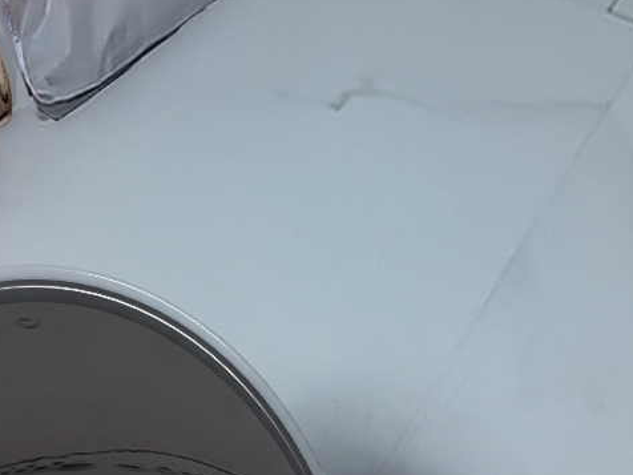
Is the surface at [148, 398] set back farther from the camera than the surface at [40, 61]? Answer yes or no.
No
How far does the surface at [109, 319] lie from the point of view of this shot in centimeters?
Depth: 20.0 centimetres.
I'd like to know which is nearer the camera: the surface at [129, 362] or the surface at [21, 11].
Should be the surface at [129, 362].
